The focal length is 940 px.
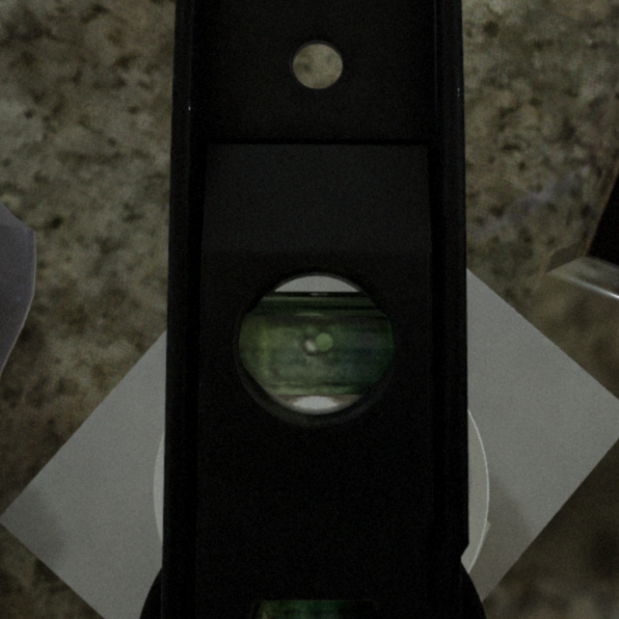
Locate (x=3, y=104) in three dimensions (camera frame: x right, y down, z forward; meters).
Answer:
(-0.125, -0.084, 0.379)

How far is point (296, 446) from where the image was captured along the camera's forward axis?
121 mm

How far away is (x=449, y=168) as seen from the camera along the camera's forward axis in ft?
0.398

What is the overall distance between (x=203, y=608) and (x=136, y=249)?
0.271 m

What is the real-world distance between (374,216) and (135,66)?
0.283 metres

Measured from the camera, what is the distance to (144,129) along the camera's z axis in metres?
0.379

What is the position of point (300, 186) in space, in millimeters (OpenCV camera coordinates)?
(-1, -16, 124)

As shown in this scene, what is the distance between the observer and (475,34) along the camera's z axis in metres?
0.379

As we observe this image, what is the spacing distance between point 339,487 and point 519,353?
201 millimetres

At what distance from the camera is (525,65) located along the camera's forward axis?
0.378m

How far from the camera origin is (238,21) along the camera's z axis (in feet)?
0.420

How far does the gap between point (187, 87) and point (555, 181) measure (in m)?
0.281

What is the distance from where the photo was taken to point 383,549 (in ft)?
0.394

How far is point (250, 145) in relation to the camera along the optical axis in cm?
12.7

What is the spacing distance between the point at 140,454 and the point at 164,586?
0.194 m

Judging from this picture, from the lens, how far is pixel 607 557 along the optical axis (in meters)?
0.374

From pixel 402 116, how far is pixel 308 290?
185mm

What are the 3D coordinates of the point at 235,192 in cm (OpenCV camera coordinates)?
(-1.0, -1.6, 12.4)
